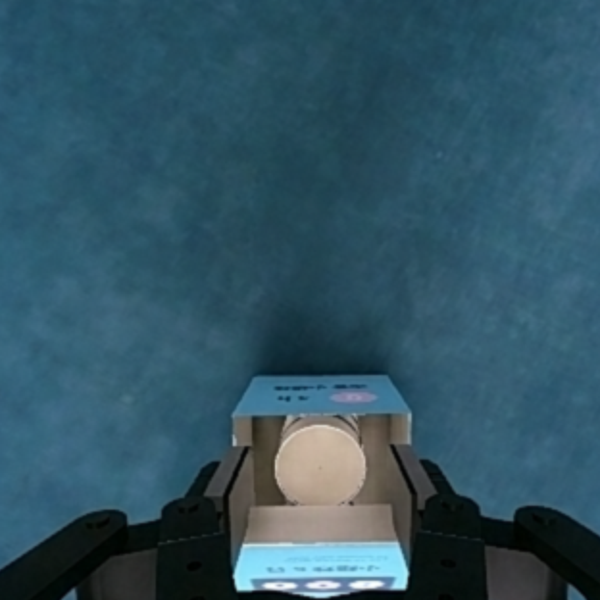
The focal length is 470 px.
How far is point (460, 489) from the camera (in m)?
0.271
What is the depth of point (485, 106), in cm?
23.7
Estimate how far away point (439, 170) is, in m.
0.243
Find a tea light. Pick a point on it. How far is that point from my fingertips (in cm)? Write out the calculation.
Where the fingertips would meet: at (319, 482), depth ≈ 14.9 cm
Tea light: at (324, 472), depth ≈ 19.9 cm
Forward = object depth − fingertip depth = 19.9 − 14.9 = 5.0 cm
Right of the fingertips ≈ 0.2 cm
Down from the fingertips ≈ 1.1 cm
Distance = √(forward² + right² + down²) = √(5.0² + 0.2² + 1.1²) = 5.1 cm
